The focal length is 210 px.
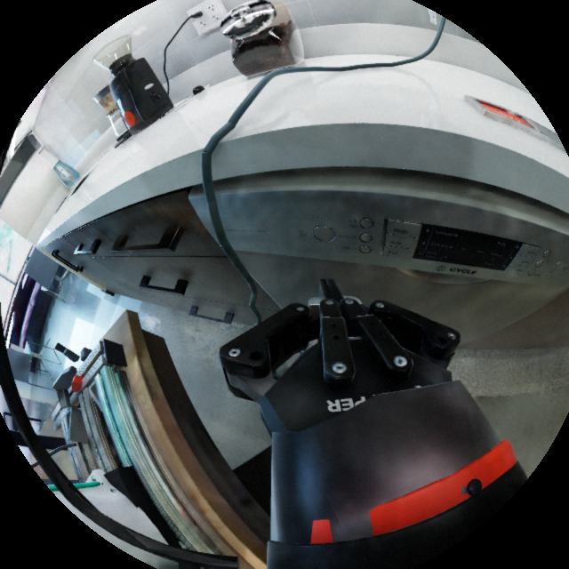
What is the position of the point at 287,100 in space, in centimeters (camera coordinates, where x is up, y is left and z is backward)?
(18.9, -0.3, -16.3)

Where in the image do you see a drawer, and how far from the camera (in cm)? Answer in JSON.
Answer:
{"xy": [218, 283], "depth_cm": 50.9}

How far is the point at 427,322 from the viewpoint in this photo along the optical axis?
0.100 meters

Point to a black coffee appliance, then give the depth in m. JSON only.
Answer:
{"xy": [147, 92], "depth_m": 0.353}

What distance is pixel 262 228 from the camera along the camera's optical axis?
218 millimetres

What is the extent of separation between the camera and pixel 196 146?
161mm

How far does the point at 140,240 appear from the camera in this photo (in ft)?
1.225

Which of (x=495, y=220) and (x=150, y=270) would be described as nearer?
(x=495, y=220)

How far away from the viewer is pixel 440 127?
0.299 ft

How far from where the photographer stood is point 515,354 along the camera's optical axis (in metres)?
0.558

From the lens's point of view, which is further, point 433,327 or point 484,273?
point 484,273

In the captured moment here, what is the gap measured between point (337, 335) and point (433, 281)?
0.708 feet

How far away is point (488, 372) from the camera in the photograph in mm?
590

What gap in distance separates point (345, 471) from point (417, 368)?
6.4cm

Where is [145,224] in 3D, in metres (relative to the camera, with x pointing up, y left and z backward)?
(0.105, 0.243, -0.310)

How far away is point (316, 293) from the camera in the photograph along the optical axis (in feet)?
1.191

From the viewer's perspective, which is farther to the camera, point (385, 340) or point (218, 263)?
point (218, 263)

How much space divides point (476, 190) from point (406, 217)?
74 mm

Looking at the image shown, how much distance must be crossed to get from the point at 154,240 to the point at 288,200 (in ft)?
1.040
